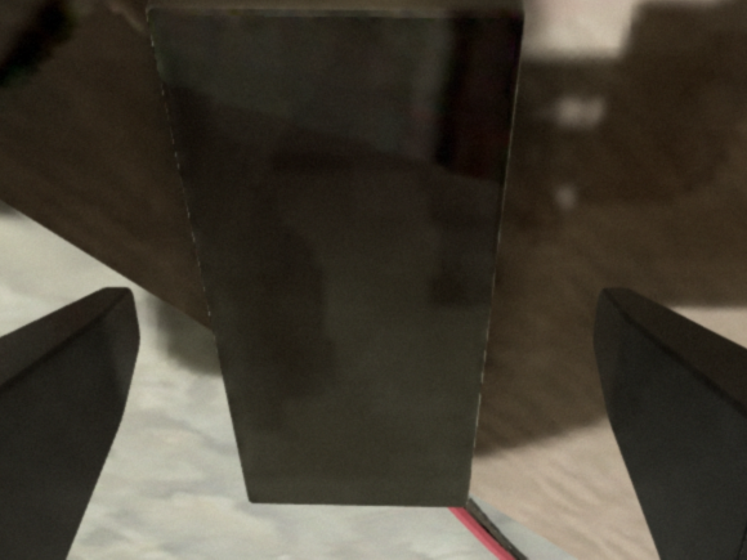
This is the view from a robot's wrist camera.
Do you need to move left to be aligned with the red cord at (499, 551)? No
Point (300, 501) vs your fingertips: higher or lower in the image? In the image, point (300, 501) appears lower than the fingertips.
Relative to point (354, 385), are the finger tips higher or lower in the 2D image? In the 2D image, the finger tips appear higher than point (354, 385).
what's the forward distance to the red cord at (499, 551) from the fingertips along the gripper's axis Around 6.1 centimetres to go.
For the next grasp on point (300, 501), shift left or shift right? Left, judging by the image.
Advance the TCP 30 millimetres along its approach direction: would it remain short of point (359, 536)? Yes
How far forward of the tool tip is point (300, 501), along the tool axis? Around 1.1 centimetres forward.
